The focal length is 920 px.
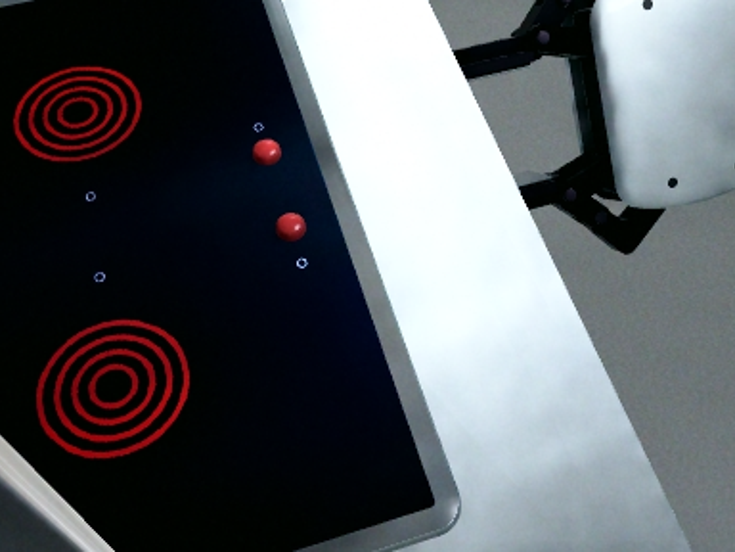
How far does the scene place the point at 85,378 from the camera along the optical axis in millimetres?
304

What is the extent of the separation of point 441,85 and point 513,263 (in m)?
0.09

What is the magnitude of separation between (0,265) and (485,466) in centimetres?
18.2

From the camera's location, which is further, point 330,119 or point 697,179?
point 697,179

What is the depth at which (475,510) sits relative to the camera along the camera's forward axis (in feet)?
0.92

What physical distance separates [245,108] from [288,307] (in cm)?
9.3

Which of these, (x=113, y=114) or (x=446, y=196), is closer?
(x=446, y=196)

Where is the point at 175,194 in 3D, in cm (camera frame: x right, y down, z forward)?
(-7.1, -3.0, 34.2)

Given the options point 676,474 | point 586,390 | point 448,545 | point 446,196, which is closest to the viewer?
point 448,545

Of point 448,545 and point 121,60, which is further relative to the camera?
point 121,60

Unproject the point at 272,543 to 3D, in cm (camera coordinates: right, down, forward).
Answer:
(-2.8, 7.9, 27.3)

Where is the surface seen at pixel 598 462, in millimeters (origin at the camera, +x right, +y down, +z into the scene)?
(73, 59, 285)

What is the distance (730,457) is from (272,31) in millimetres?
932

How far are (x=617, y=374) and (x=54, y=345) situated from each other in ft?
3.18

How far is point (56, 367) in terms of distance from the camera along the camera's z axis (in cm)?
30.6

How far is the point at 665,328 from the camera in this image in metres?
1.21

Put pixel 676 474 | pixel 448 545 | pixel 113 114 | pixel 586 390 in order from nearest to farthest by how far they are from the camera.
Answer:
pixel 448 545 < pixel 586 390 < pixel 113 114 < pixel 676 474

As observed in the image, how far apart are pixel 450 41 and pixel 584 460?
1292mm

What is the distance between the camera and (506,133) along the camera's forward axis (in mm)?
1392

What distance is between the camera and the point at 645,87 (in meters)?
0.41

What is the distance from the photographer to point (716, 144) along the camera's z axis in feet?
1.37

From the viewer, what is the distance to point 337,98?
0.37 meters

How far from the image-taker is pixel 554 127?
1395 millimetres
